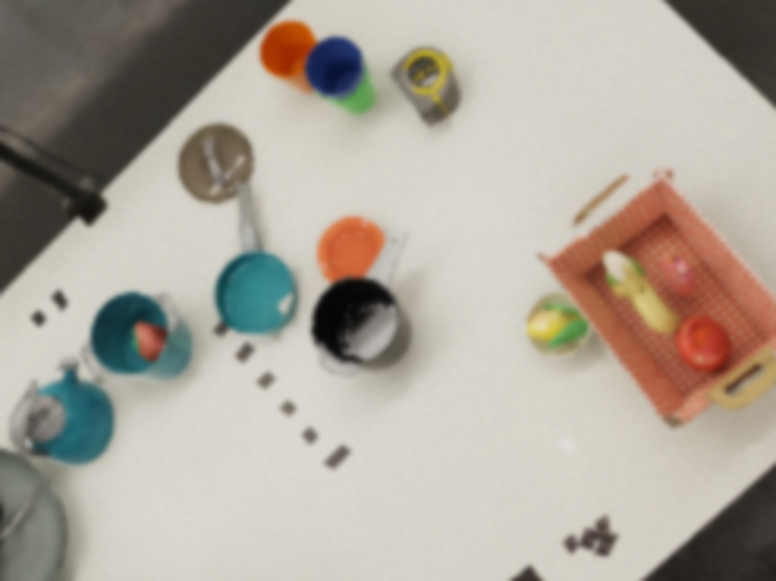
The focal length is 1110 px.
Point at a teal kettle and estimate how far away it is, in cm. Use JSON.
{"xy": [83, 441], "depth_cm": 152.0}
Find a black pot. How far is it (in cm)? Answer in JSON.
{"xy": [372, 325], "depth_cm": 148.0}
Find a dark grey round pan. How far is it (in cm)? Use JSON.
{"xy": [20, 478], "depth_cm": 158.3}
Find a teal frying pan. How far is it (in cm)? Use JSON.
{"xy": [249, 296], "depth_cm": 152.5}
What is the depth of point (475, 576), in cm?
142.5
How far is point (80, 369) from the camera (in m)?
1.579
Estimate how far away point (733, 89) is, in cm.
139.5
